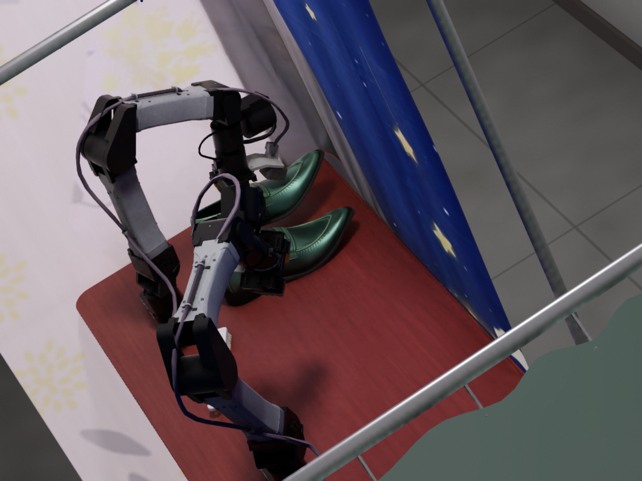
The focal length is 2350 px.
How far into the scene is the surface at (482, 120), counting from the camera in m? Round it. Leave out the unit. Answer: 3.5
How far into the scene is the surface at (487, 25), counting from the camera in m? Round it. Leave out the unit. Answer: 6.2
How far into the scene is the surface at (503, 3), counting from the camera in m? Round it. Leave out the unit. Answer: 6.2
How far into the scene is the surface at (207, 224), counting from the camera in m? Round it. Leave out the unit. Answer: 3.8
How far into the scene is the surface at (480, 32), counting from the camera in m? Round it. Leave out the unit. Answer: 6.2
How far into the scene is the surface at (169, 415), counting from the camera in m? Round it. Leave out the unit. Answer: 4.3
